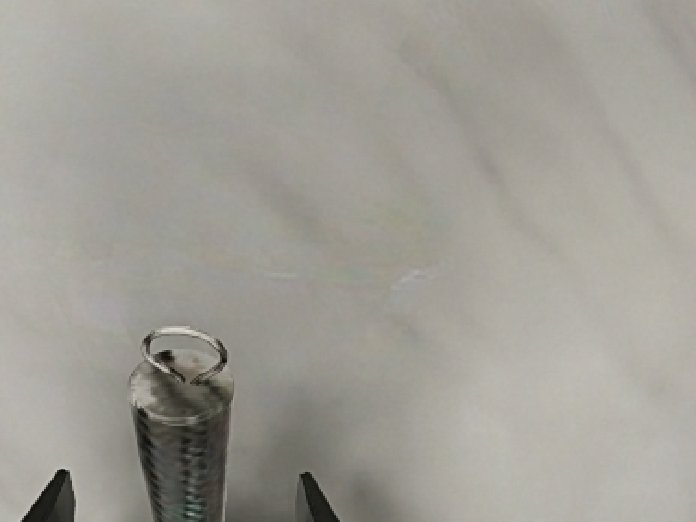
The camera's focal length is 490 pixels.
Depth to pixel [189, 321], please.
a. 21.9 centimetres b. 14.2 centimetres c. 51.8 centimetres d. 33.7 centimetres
b
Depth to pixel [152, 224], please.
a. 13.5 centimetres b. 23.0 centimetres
a
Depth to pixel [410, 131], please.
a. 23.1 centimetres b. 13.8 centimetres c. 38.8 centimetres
b
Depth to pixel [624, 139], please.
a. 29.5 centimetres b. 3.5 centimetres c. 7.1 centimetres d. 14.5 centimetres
d
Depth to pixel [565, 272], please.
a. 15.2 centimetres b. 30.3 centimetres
a
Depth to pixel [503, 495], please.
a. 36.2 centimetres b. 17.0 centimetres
b
